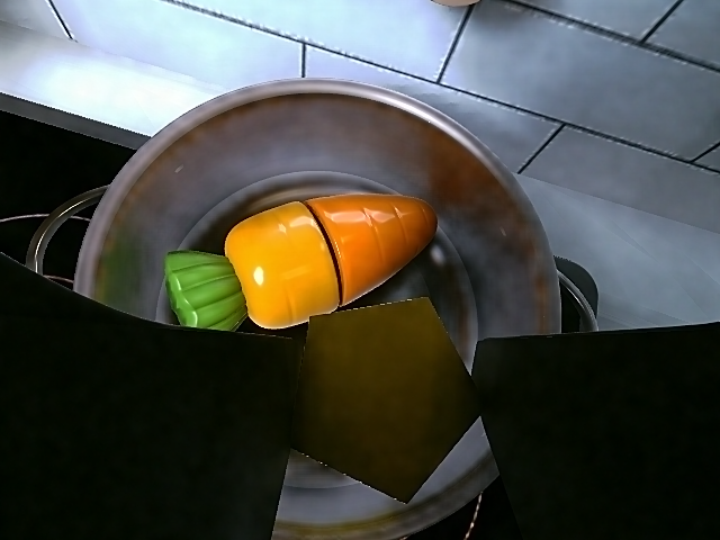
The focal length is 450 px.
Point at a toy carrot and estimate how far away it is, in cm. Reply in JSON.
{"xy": [395, 230], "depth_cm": 14.2}
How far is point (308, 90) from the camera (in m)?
0.131
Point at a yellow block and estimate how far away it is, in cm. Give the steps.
Location: (410, 396)
Opposite edges: (342, 473), (428, 297)
Span in the image = sqrt((428 - 342)**2 + (473 - 297)**2) = 196 px
Real span ~ 3.9 cm
Distance = focal length * real span / span in the image = 450 * 3.9 / 196 = 9.0 cm
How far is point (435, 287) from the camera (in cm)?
17.2
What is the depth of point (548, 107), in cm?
15.9
